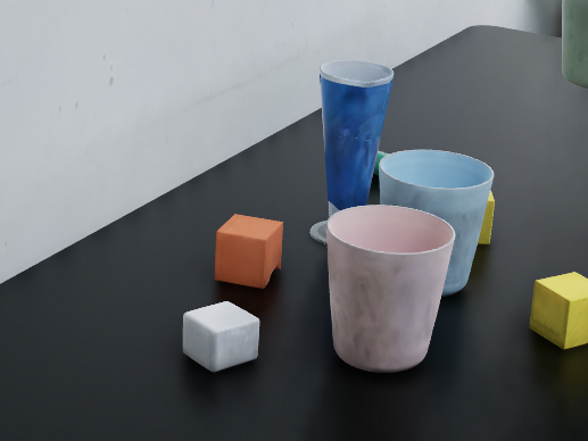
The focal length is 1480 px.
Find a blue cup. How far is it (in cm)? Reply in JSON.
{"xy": [366, 105], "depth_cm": 102.1}
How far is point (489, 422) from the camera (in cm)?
83.4
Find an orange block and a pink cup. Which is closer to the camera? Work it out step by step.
Orange block: at (240, 236), depth: about 96.6 cm
Pink cup: at (373, 290), depth: about 84.7 cm
Comparison: 84.7 < 96.6
Closer: pink cup
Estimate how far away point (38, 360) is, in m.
0.85
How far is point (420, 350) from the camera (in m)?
0.88
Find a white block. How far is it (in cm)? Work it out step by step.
Location: (235, 337)
Edge pixels: (183, 336), (259, 336)
Size in pixels = 259 - 183 = 76 px
Real size: about 4.5 cm
Depth = focal length * real size / size in pixels = 1480 * 4.5 / 76 = 87.6 cm
